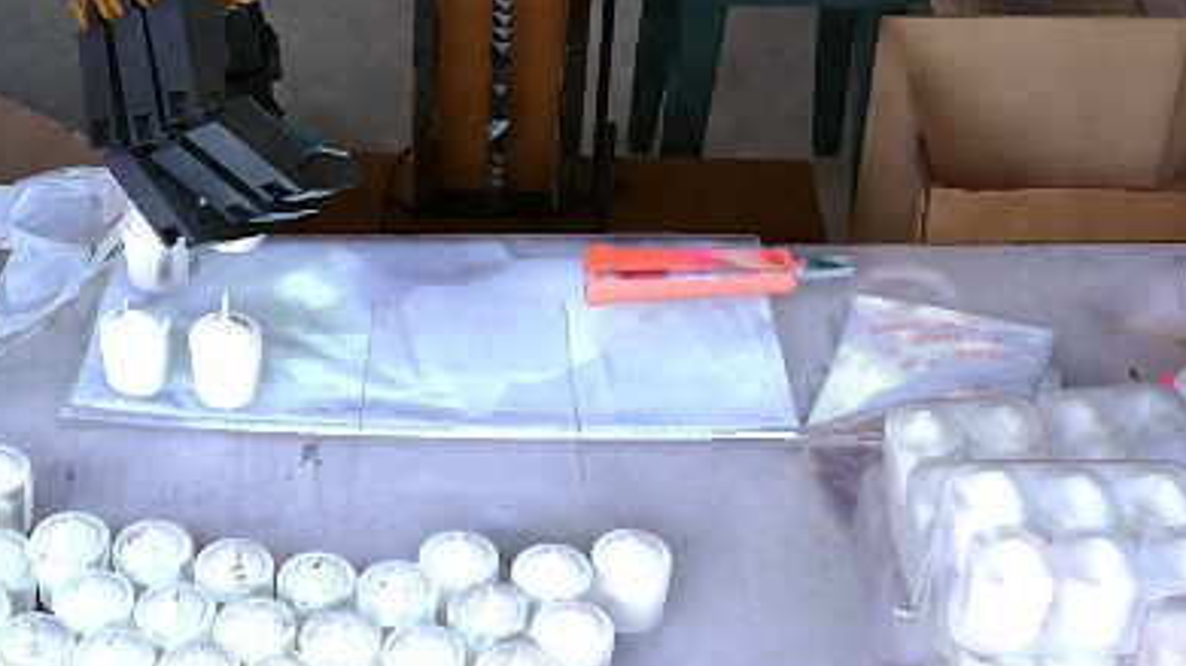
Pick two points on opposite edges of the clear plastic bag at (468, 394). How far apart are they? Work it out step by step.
Physical size ≈ 11.4 cm
Endpoints: (362, 390), (574, 399)
Apparent size = √((574 - 362)² + (399 - 390)²) = 212 px
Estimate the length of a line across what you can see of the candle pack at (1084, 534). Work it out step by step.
Physical size ≈ 8.6 cm
Endpoints: (1084, 459), (1084, 653)
Apparent size = 653 - 459 = 194 px
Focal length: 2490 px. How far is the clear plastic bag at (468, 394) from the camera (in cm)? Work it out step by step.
Distance from the camera = focal length · physical size / apparent size = 2490 · 11.4 / 212 = 133.9 cm
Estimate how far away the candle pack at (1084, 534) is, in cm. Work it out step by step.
Distance from the camera = focal length · physical size / apparent size = 2490 · 8.6 / 194 = 110.4 cm
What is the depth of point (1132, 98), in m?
2.028
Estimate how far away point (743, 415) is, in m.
1.333
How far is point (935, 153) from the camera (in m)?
2.065
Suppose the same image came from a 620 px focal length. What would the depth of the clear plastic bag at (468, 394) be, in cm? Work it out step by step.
Distance from the camera = focal length · physical size / apparent size = 620 · 11.4 / 212 = 33.3 cm
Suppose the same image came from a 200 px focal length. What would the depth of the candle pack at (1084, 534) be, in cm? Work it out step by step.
Distance from the camera = focal length · physical size / apparent size = 200 · 8.6 / 194 = 8.9 cm
